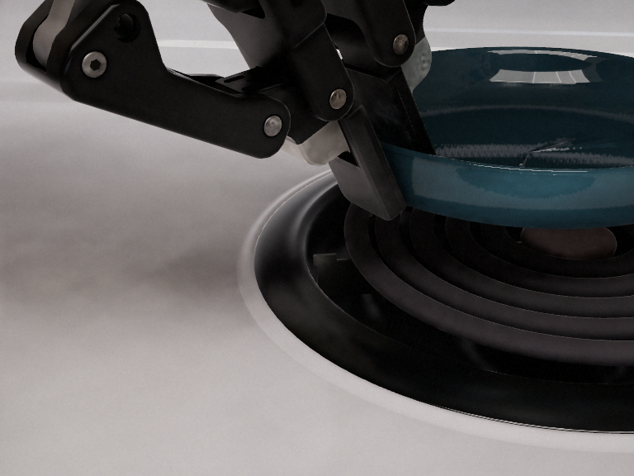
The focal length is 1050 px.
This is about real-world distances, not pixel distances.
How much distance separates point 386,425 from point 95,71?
111 millimetres

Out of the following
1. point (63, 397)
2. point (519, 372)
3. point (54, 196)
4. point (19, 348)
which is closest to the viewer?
point (63, 397)

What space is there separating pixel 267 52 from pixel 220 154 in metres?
0.17

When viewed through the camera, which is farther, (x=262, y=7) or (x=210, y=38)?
(x=210, y=38)

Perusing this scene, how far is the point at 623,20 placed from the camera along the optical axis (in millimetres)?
464

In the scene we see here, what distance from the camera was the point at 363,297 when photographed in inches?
13.07

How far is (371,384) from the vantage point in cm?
27.0

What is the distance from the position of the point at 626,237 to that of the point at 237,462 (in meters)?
0.20

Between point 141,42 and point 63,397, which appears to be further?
point 63,397

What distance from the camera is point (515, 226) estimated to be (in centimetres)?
27.1

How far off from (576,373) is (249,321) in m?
0.11

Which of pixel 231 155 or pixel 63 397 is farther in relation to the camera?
pixel 231 155

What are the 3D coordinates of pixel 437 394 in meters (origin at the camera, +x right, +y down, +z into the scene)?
(0.030, 0.039, 0.263)

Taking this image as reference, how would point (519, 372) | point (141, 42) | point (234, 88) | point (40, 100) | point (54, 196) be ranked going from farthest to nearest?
1. point (40, 100)
2. point (54, 196)
3. point (519, 372)
4. point (234, 88)
5. point (141, 42)

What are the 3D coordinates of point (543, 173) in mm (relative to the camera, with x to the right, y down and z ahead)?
(56, -16, 258)

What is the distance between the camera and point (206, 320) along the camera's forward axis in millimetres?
303

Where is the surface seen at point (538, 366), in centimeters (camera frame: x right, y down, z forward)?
(7.1, 4.1, 33.4)

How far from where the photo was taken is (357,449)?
248 mm

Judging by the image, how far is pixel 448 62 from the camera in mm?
366

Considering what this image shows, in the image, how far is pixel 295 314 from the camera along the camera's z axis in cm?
29.9

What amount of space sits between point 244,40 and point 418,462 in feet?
0.35

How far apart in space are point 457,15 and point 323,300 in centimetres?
21.9

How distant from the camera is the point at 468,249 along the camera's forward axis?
1.034ft
